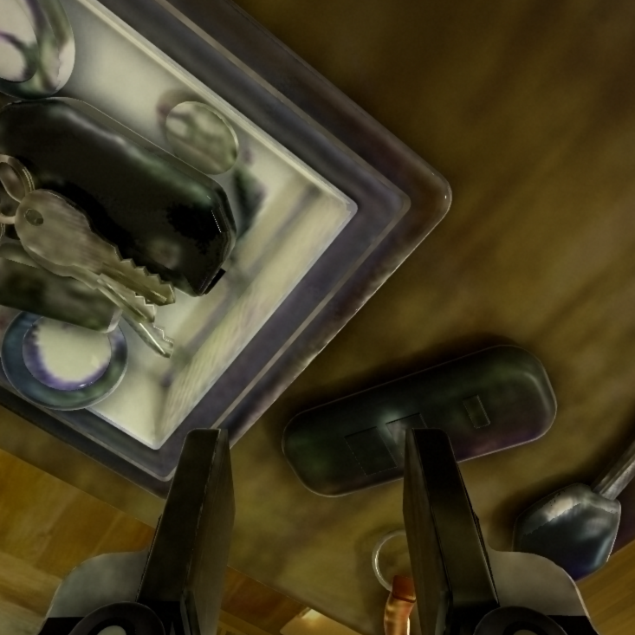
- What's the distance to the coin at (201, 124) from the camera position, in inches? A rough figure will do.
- Depth: 6in.
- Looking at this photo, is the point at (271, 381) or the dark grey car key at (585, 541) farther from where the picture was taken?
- The more distant is the dark grey car key at (585, 541).
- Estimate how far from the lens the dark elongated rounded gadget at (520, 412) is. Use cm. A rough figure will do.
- 18cm, roughly.
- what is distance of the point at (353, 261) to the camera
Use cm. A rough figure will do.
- 15cm from the camera.
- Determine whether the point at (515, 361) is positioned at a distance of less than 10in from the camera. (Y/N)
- Y
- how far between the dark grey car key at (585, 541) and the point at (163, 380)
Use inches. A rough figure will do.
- I'd say 6in.
